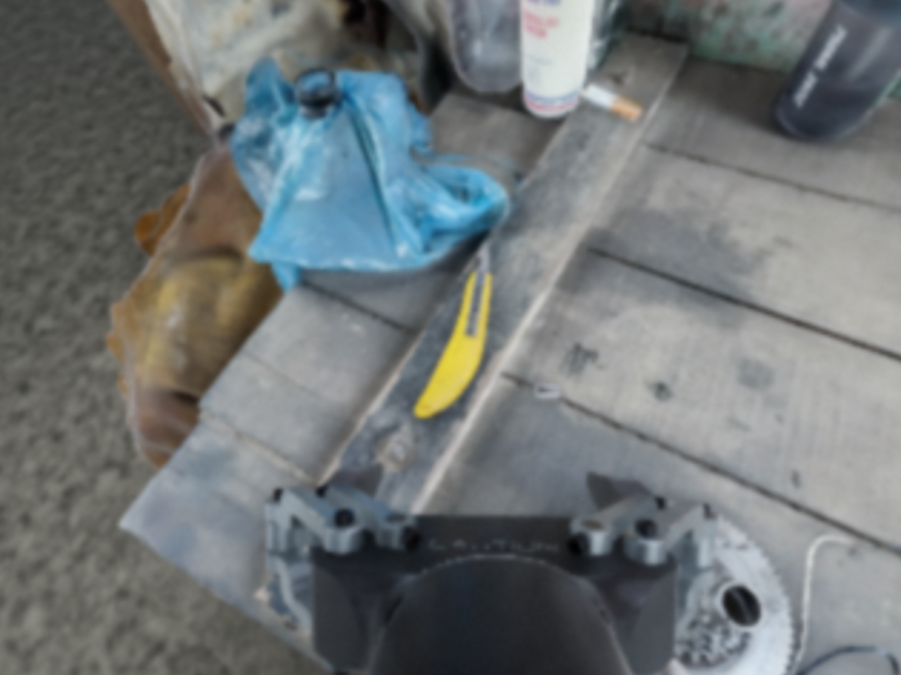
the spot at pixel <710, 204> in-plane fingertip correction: Right: 21cm / up: 19cm
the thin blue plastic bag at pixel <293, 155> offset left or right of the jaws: Left: 18cm
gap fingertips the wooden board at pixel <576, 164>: 32cm
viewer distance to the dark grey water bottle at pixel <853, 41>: 35cm
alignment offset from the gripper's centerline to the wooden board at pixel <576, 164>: Right: 9cm / up: 23cm
